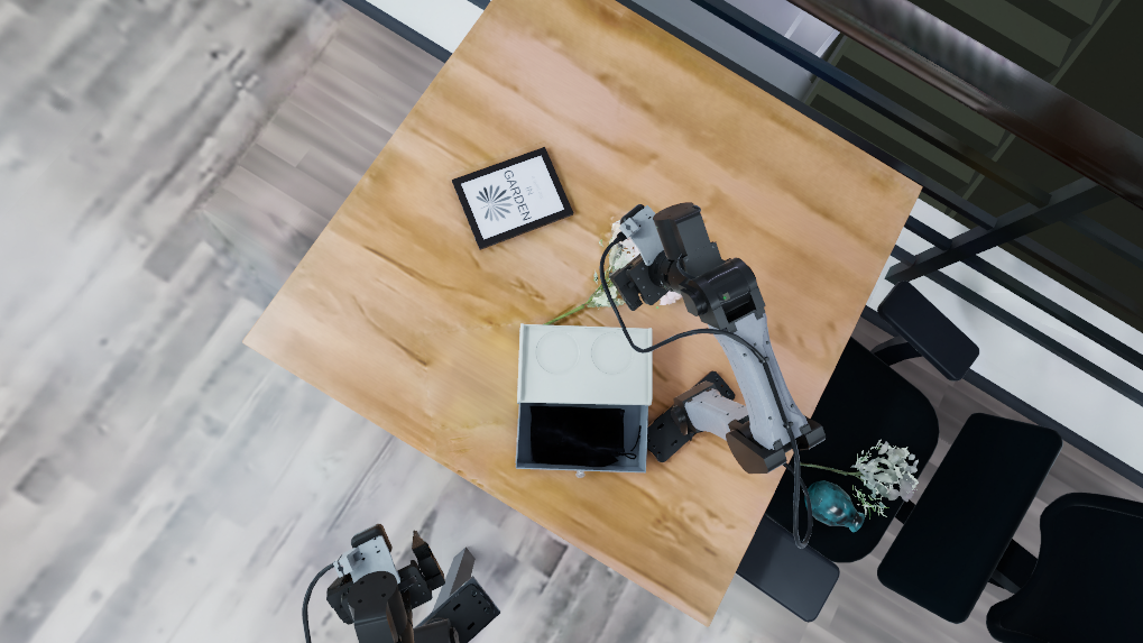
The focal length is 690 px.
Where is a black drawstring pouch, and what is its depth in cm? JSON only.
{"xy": [591, 447], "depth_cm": 126.4}
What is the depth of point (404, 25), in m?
2.212
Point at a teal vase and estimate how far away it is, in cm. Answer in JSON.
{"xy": [836, 512], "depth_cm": 156.3}
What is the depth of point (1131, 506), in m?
1.355
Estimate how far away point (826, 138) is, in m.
1.504
